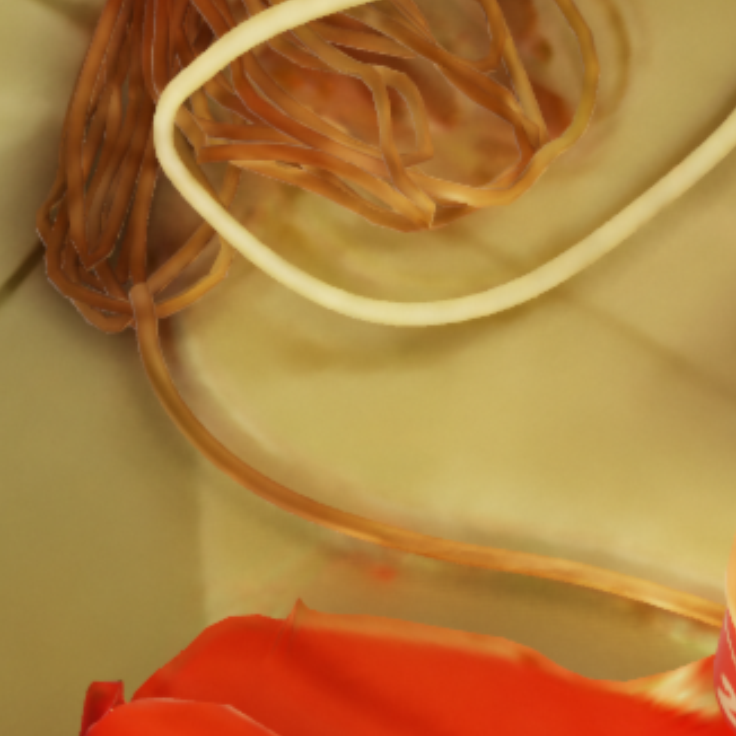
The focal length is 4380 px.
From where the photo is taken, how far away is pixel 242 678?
3.326 feet

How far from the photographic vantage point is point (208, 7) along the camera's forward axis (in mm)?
1126

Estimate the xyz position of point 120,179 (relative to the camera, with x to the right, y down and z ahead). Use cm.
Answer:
(-6.3, -4.8, 112.7)

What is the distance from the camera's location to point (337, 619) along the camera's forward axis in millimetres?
1016

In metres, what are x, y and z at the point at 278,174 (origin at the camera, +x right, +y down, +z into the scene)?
(-0.023, -0.049, 1.113)

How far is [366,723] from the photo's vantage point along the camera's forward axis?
1011mm

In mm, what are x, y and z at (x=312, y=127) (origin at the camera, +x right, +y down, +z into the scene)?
(-14, -61, 1121)

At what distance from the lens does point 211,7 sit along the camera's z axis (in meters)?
1.13

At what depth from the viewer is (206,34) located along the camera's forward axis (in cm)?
113.6

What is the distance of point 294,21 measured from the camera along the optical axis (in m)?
1.11

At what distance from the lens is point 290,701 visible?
1.01 meters

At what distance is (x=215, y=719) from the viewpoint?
964 mm
